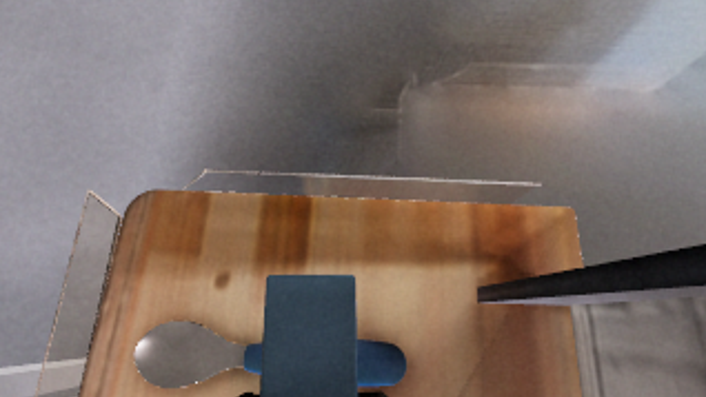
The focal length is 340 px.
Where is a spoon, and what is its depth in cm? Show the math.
Location: (163, 349)
Edges: (197, 324), (197, 383)
Size in pixels = 383 - 324 = 59 px
Real size ≈ 2.8 cm
Depth = focal length × real size / size in pixels = 340 × 2.8 / 59 = 16.1 cm
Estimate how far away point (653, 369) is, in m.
0.13
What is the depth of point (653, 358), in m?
0.13
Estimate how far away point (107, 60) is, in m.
0.92
